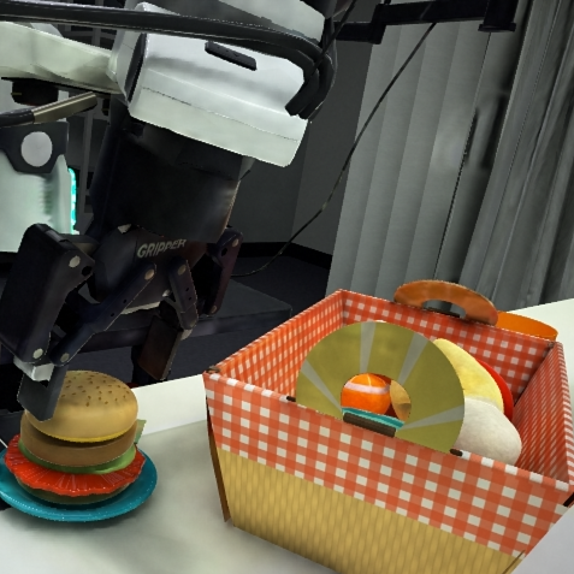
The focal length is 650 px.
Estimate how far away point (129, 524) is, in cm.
37.0
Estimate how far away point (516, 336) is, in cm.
51.7
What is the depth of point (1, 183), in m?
0.673
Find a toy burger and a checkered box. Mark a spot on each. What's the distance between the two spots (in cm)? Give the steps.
Toy burger: at (87, 473), depth ≈ 37.0 cm
Checkered box: at (333, 506), depth ≈ 33.7 cm
Offset in the image plane ≈ 13.5 cm
Depth offset = 37.0 − 33.7 = 3.3 cm
Distance = √(offset in the image plane² + depth offset²) = √(13.5² + 3.3²) = 13.9 cm
